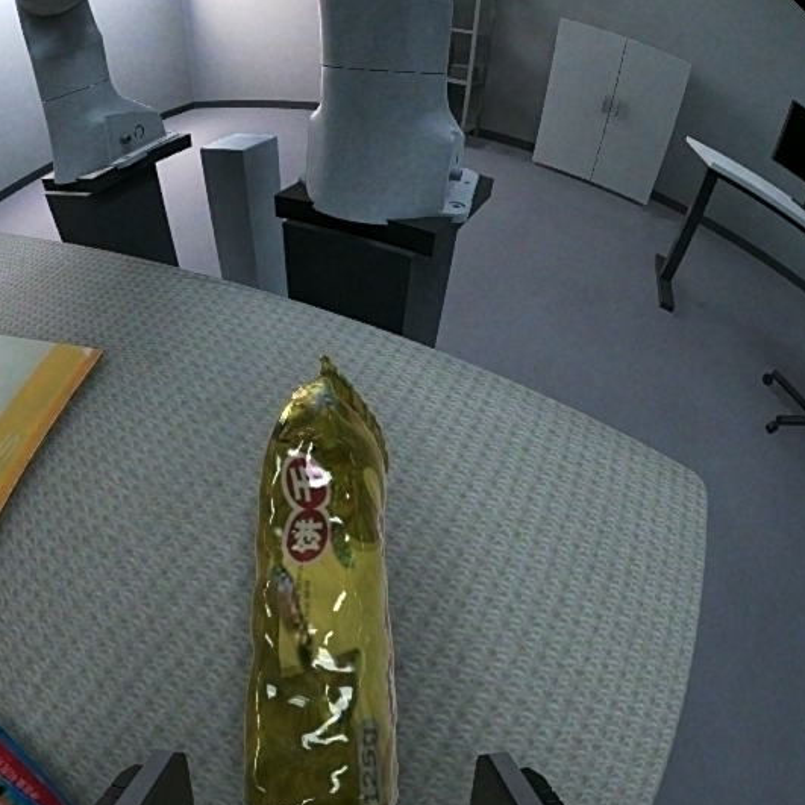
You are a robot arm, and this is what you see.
The horizontal offset in the image from the tool tip to the spot at (263, 732) is 0.020 m to the left.
The gold biscuit bag at (294, 695) lies roughly 0.033 m from the fingertips.
Of the spot at (350, 147) and the spot at (384, 638), the fingers are closer to the spot at (384, 638).
From the viewpoint of this photo, the spot at (263, 732) is 0.114 m away.
